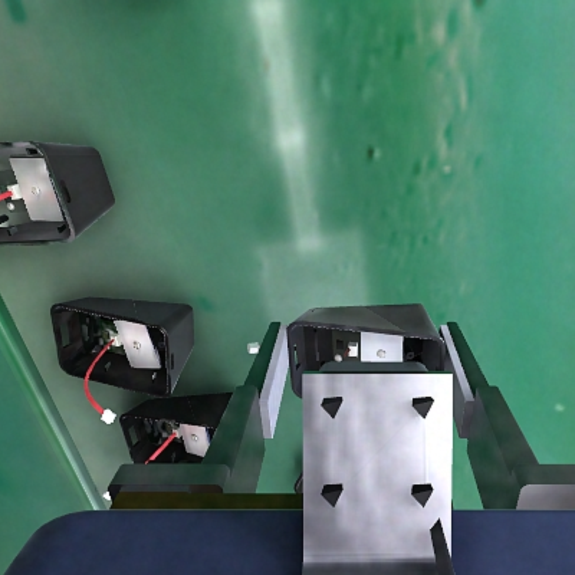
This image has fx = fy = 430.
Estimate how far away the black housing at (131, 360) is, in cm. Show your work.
Actual size ~ 6.5 cm
Opposite edges: (57, 360), (186, 360)
Size in the image = 186 - 57 = 129 px
Depth = focal length * actual size / size in the image = 430 * 6.5 / 129 = 21.7 cm
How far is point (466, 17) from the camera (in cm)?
21.6
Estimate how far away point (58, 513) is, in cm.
26.9
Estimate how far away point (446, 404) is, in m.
0.078
